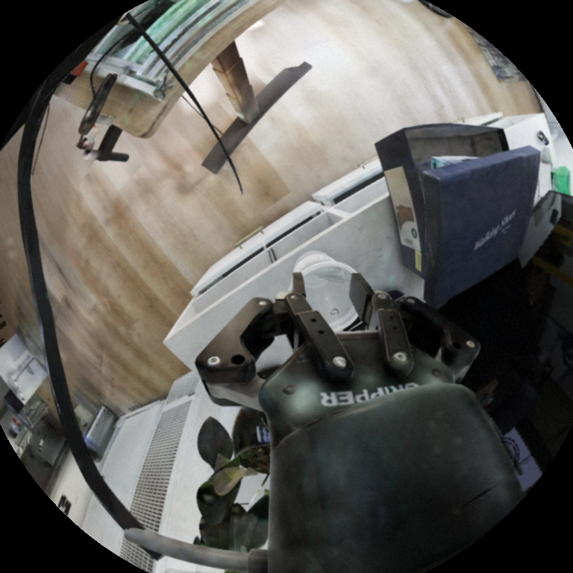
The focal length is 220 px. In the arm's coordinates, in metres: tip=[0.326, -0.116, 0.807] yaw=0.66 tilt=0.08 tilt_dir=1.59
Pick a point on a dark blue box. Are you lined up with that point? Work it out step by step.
Dark blue box: at (488, 200)
Spot straight below the gripper: (284, 209)
Gap right in the image ≈ 0.279 m
Gap up in the image ≈ 0.101 m
Image right, in the arm's axes = (cos(yaw), sin(yaw)) = (cos(0.66), sin(0.66)) = (0.790, 0.613)
Image up, in the arm's axes = (-sin(yaw), cos(yaw)) = (-0.613, 0.790)
Move = gap right × image right + gap up × image up = 0.279 × (0.790, 0.613) + 0.101 × (-0.613, 0.790) = (0.158, 0.251) m
Target = tip + move = (0.326, -0.116) + (0.158, 0.251) = (0.484, 0.135) m
Distance to move = √(0.158² + 0.251²) = 0.297 m
Lined up (within 0.02 m)? 0.297 ≥ 0.02, so no
